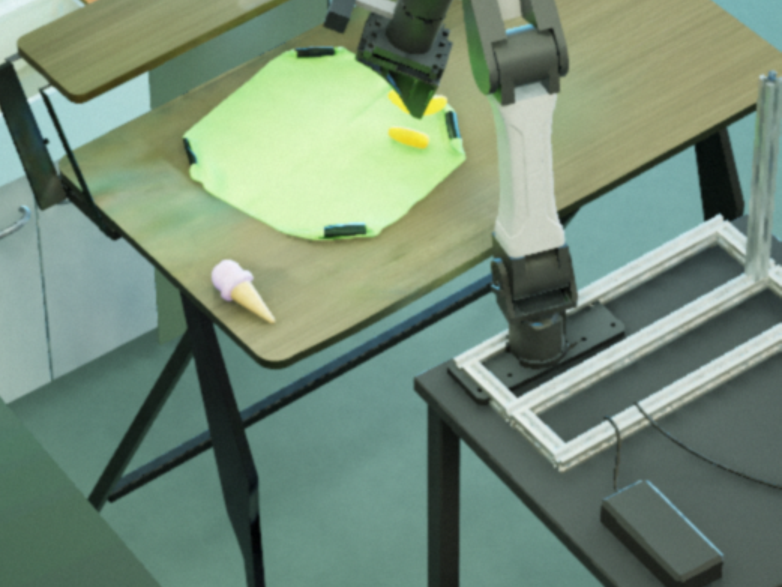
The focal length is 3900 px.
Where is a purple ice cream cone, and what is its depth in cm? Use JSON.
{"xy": [233, 279], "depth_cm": 430.8}
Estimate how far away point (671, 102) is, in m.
4.568
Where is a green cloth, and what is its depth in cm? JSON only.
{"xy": [288, 158], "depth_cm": 450.8}
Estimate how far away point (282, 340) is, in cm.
429.0
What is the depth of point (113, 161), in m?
4.514
